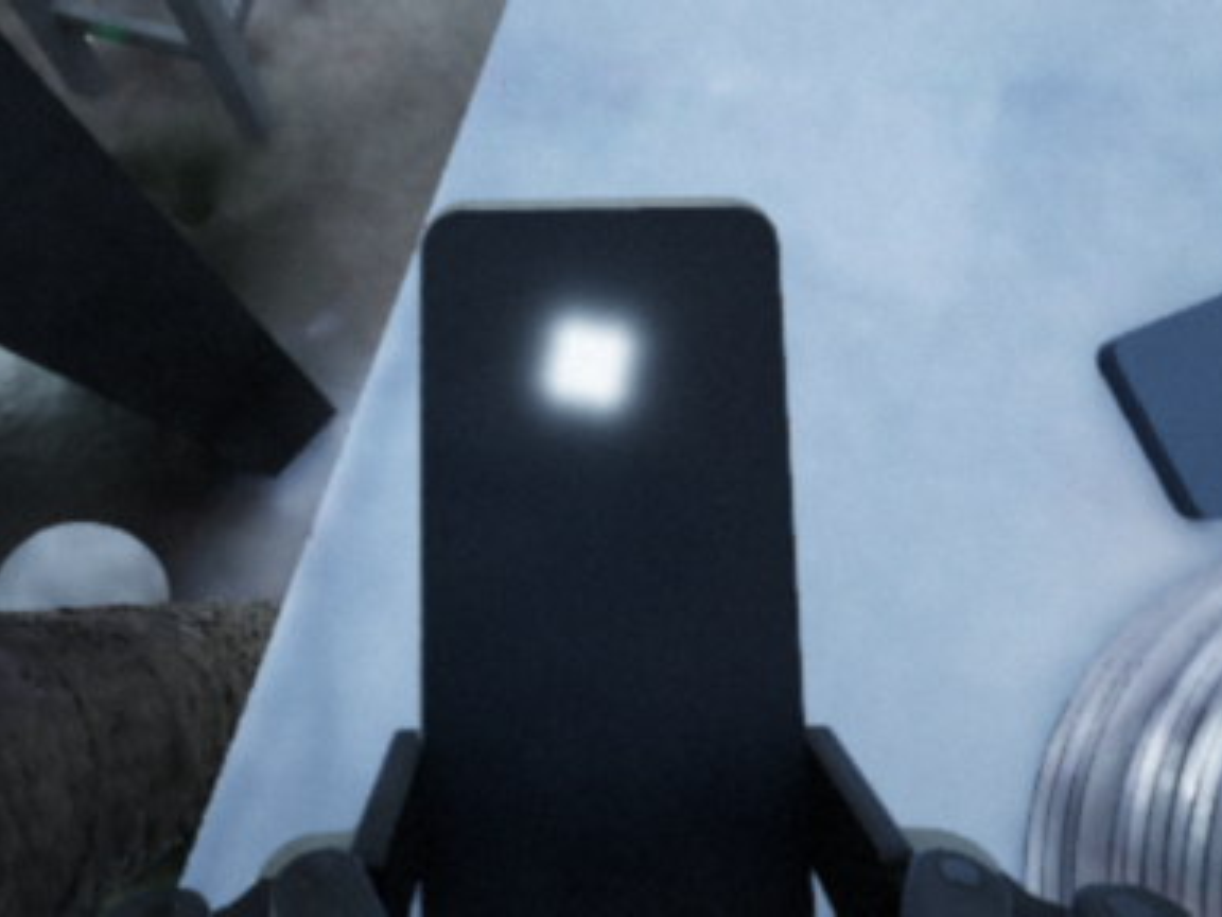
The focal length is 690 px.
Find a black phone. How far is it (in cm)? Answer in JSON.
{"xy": [593, 788], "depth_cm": 12.9}
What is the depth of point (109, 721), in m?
0.415
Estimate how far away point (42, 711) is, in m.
0.366
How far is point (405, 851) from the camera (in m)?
0.114
